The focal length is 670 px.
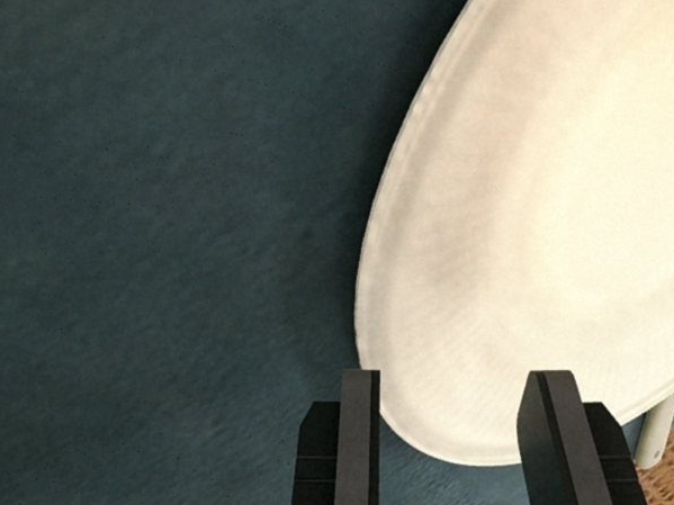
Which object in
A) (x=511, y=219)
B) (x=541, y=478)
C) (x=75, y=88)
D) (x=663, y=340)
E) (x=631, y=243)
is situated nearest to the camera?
(x=75, y=88)

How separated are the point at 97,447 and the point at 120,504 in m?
0.022

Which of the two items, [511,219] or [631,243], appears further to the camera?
[631,243]

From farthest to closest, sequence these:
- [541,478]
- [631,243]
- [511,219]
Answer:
1. [631,243]
2. [511,219]
3. [541,478]

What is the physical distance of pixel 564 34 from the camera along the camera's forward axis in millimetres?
112

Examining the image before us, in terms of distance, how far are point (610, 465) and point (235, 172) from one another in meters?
0.076

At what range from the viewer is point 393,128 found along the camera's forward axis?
0.386 feet

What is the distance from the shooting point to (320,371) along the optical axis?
5.98 inches

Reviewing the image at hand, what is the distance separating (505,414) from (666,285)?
0.070 meters

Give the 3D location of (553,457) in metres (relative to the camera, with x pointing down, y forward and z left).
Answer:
(0.033, 0.106, -0.035)

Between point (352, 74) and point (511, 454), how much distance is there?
0.478 feet

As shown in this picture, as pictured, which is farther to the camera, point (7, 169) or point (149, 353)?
point (149, 353)

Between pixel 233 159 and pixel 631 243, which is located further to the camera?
pixel 631 243

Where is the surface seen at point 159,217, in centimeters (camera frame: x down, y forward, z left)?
(-0.5, 10.3, 2.7)

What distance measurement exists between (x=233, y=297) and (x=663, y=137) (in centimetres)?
11.0

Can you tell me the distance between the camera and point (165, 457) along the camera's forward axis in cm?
14.1

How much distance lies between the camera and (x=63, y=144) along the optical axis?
0.290 feet

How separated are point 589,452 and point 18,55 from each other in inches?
3.83

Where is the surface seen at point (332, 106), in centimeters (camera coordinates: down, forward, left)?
(-2.3, 10.8, 0.1)

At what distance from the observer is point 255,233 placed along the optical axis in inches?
4.56

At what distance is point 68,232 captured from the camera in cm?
9.7

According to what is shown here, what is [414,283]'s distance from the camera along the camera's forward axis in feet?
0.433

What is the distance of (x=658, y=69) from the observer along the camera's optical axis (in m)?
0.143
